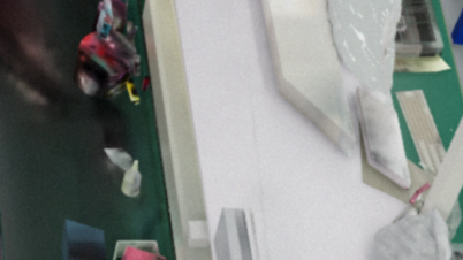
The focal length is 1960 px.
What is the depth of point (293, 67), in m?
3.901
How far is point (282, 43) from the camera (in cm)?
392.9
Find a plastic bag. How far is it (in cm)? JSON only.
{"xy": [415, 238], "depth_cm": 371.1}
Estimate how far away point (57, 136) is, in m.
4.249
